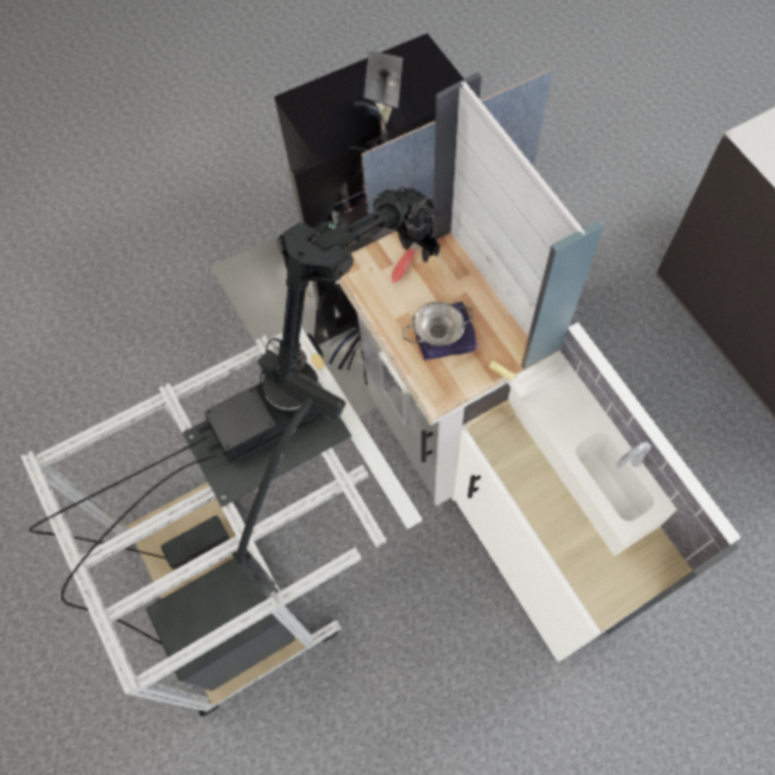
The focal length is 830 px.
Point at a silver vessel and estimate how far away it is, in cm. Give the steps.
Pixel: (445, 331)
Endpoints: (438, 302), (438, 345)
Span in pixels = 345 - 302 = 43 px
Actual span ≈ 8.3 cm
Depth = focal length × actual span / span in pixels = 830 × 8.3 / 43 = 160.2 cm
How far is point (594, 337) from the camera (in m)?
2.304
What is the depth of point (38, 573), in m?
1.954
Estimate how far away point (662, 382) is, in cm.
225.8
